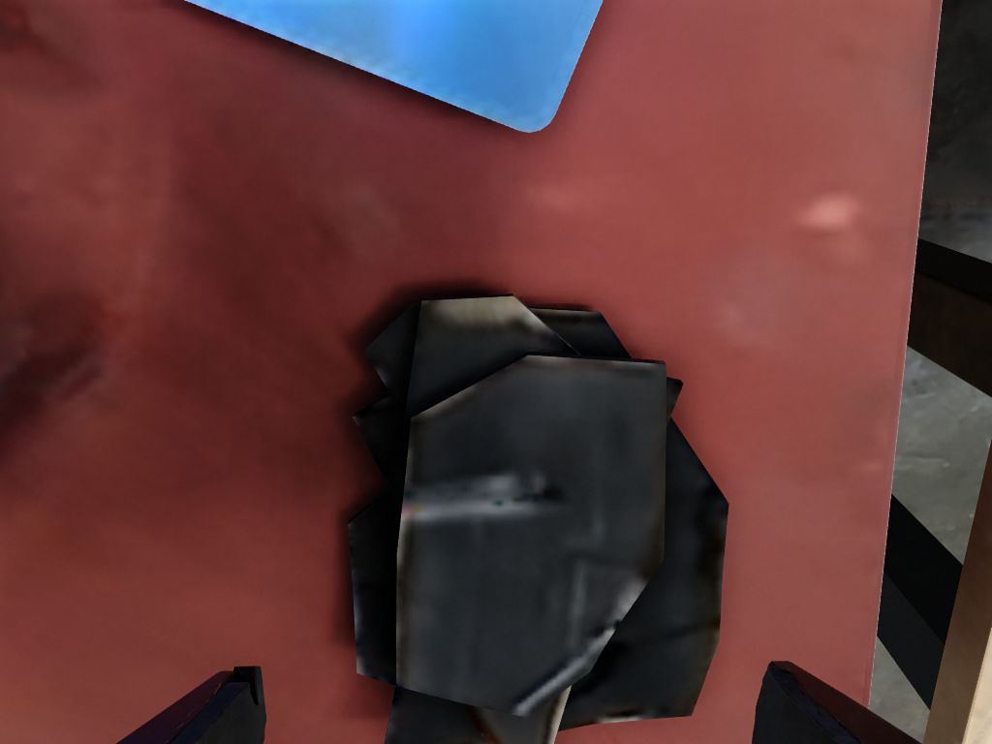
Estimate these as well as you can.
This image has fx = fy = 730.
Not the length, the width: how wide is the small dark scrap located at <512, 612>, in inches? Roughly is fine.
2 in
